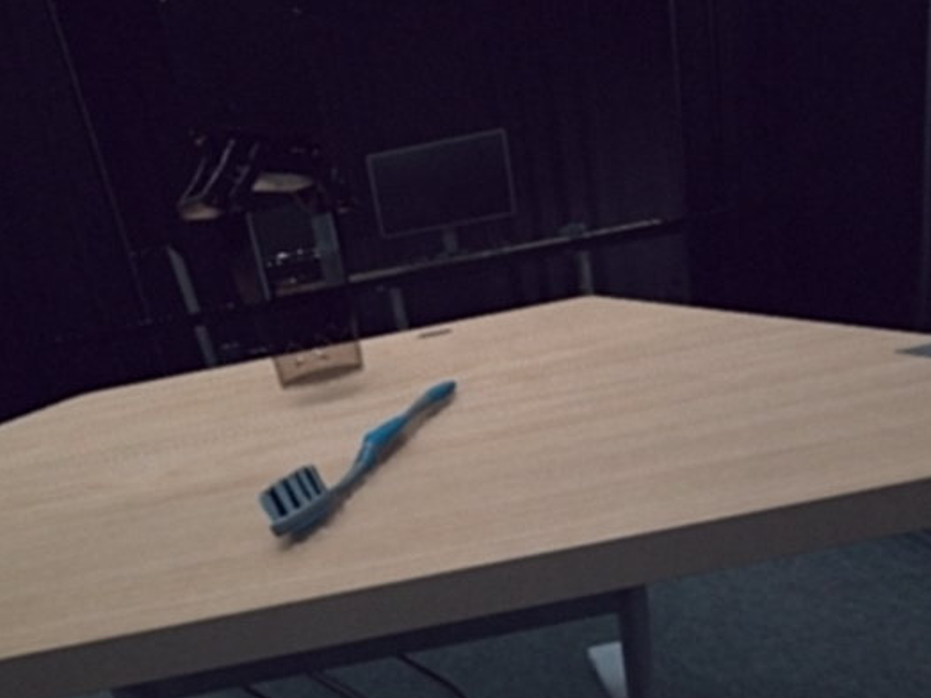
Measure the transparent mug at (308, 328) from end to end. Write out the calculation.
Real span ~ 9.9 cm
Opposite edges: (294, 253), (320, 386)
Apparent span = sqrt((320 - 294)**2 + (386 - 253)**2) = 136 px
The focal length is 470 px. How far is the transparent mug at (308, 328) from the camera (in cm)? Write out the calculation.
Distance from the camera = focal length * real span / apparent span = 470 * 9.9 / 136 = 34.2 cm
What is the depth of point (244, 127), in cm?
31.8
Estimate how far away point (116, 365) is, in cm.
167.3
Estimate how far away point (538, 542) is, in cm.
14.0
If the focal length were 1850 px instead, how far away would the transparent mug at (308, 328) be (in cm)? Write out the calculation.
Distance from the camera = focal length * real span / apparent span = 1850 * 9.9 / 136 = 134.7 cm
